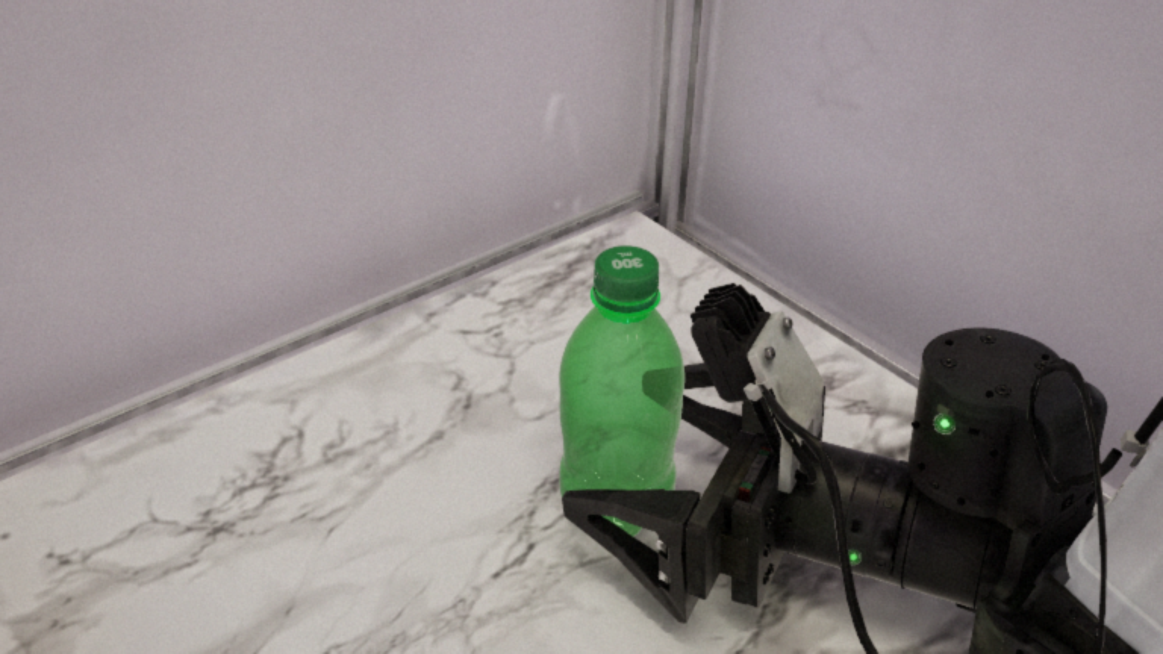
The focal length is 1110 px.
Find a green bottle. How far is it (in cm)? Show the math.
Position in the image: (598, 379)
Opposite edges: (560, 391), (684, 391)
Span in the image = 684 - 560 = 124 px
True span ≈ 6.0 cm
Distance = focal length * true span / span in the image = 1110 * 6.0 / 124 = 53.7 cm
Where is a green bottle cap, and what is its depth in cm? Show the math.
Position in the image: (633, 282)
Opposite edges: (593, 274), (658, 274)
Span in the image = 658 - 593 = 65 px
True span ≈ 3.0 cm
Distance = focal length * true span / span in the image = 1110 * 3.0 / 65 = 51.2 cm
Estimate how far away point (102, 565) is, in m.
0.570
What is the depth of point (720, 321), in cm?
48.7
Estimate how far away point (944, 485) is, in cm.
46.6
